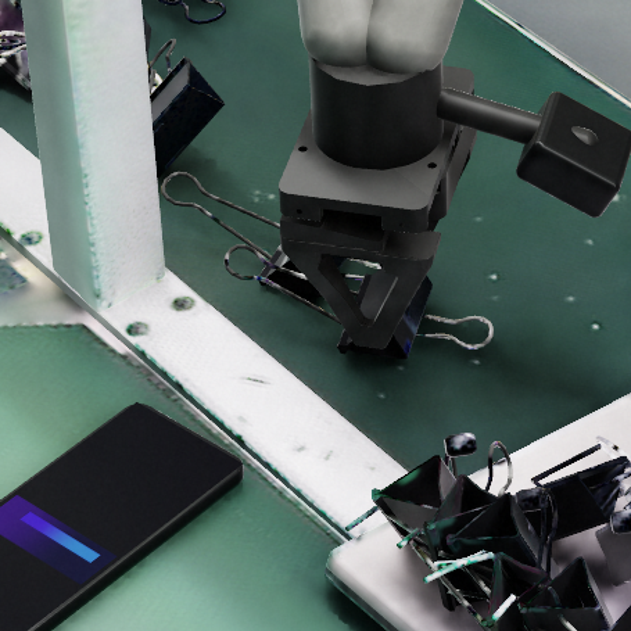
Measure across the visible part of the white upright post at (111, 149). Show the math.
Actual size ≈ 5.4 cm
Endpoints: (40, 158), (153, 145)
Size in the image = √((153 - 40)² + (158 - 145)²) = 114 px
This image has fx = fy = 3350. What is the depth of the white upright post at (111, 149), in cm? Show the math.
Depth = focal length × actual size / size in the image = 3350 × 5.4 / 114 = 158.7 cm
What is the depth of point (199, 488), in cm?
144.1
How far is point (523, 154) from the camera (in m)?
1.427
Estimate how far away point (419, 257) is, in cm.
143.1
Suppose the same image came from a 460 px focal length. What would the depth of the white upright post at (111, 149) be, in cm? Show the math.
Depth = focal length × actual size / size in the image = 460 × 5.4 / 114 = 21.8 cm
